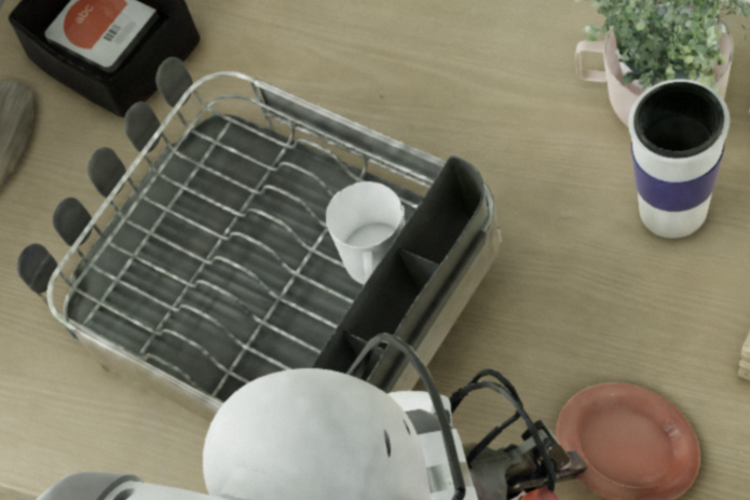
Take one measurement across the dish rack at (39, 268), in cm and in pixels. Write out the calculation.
Physical size: about 33.9 cm
Opposite edges: (122, 374), (305, 99)
Size in the image = sqrt((305 - 122)^2 + (374 - 99)^2) = 330 px
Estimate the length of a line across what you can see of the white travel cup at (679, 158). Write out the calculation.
Physical size: about 8.1 cm
Opposite edges: (632, 158), (721, 158)
Size in the image = 721 - 632 = 89 px
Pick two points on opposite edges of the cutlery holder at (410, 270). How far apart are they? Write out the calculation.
Physical size: about 7.3 cm
Opposite edges: (381, 259), (447, 302)
Size in the image = sqrt((447 - 381)^2 + (302 - 259)^2) = 79 px
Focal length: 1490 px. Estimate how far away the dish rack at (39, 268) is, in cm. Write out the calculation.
Distance from the camera = focal length * physical size / size in the image = 1490 * 33.9 / 330 = 153.1 cm
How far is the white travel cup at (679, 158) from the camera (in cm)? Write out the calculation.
Distance from the camera = focal length * physical size / size in the image = 1490 * 8.1 / 89 = 135.6 cm
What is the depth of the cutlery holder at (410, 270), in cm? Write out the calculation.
Distance from the camera = focal length * physical size / size in the image = 1490 * 7.3 / 79 = 137.7 cm
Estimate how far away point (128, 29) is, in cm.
168.0
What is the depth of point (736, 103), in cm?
154.0
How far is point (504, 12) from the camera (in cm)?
163.3
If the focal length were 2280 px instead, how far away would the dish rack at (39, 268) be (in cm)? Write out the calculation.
Distance from the camera = focal length * physical size / size in the image = 2280 * 33.9 / 330 = 234.2 cm
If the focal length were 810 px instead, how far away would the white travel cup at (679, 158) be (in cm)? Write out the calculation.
Distance from the camera = focal length * physical size / size in the image = 810 * 8.1 / 89 = 73.7 cm
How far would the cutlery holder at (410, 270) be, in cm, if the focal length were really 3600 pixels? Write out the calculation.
Distance from the camera = focal length * physical size / size in the image = 3600 * 7.3 / 79 = 332.7 cm
